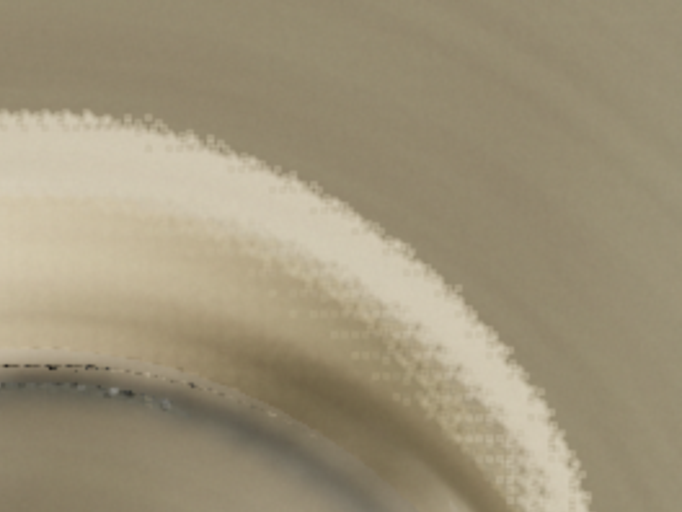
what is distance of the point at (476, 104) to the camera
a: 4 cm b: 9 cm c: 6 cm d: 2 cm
b
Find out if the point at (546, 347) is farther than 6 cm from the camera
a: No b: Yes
b
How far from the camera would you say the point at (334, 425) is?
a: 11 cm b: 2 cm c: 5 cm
a
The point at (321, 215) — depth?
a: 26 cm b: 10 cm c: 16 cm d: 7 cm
b
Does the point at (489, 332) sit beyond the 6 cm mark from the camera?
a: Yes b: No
a
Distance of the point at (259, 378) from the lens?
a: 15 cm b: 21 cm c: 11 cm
c
